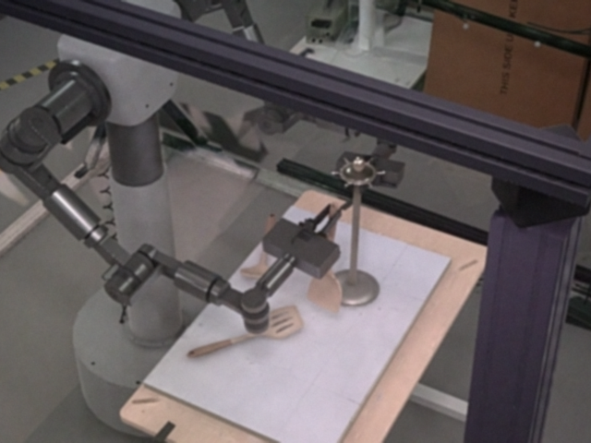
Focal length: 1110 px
Tell me how far into the scene the solid spatula at pixel (321, 288) sits, measured from the camera. (in m) Answer in JSON.
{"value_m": 2.83}
At what distance from the camera does the slotted spatula at pixel (295, 315) appear (m)? Answer in JSON.
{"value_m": 2.87}
Compute the depth of the steel utensil stand at pixel (367, 288) in camera coordinates. (in m) Answer in JSON.
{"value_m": 2.98}
Compare the depth of pixel (543, 162) and pixel (173, 205); which is closer to the camera? Answer in JSON.
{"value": "pixel (543, 162)"}
Estimate how far the steel utensil stand at pixel (367, 288) lies from the solid spatula at pixel (321, 288) in the physical scene. (in m) Answer in JSON.
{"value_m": 0.20}
